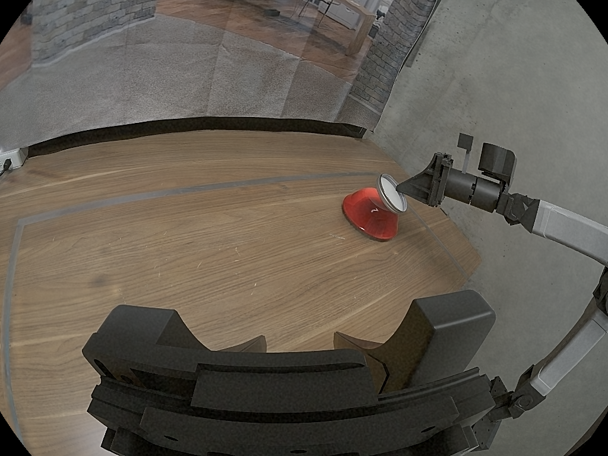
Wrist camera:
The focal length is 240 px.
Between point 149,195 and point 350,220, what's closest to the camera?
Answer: Point 149,195.
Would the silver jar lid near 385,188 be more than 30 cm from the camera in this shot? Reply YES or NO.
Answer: YES.
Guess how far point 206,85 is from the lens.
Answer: 50.5 cm.
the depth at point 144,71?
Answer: 38.6 cm.
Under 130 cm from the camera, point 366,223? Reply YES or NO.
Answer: YES.
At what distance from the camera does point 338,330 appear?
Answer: 38.0 cm.
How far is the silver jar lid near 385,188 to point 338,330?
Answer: 28.0 cm.
